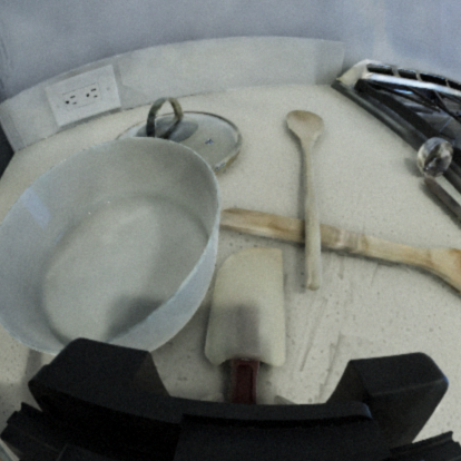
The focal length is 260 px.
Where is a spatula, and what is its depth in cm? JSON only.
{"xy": [249, 276], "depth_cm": 18.7}
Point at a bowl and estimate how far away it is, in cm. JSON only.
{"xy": [140, 209], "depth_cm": 22.4}
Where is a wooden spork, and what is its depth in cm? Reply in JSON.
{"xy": [455, 268], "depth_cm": 19.6}
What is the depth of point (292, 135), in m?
0.326
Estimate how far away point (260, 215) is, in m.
0.221
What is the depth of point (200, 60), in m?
0.362
